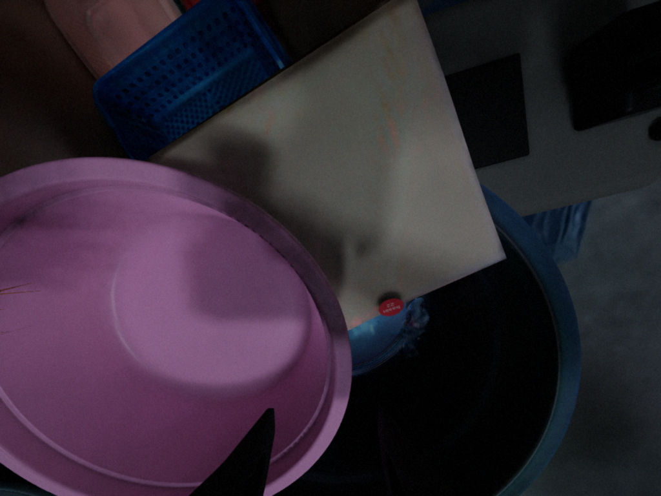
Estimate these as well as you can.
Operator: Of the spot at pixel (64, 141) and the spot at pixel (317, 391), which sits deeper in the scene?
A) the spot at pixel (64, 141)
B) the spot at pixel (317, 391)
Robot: A)
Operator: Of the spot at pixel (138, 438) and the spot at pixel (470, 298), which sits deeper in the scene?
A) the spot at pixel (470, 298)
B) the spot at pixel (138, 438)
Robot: A)
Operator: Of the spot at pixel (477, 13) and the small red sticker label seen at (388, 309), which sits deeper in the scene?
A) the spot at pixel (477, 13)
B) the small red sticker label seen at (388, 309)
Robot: A)
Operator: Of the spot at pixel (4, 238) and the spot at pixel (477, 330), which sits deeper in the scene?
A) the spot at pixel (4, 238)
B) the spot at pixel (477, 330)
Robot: B)
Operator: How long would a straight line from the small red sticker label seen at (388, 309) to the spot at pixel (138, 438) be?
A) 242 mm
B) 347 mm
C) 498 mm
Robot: A)
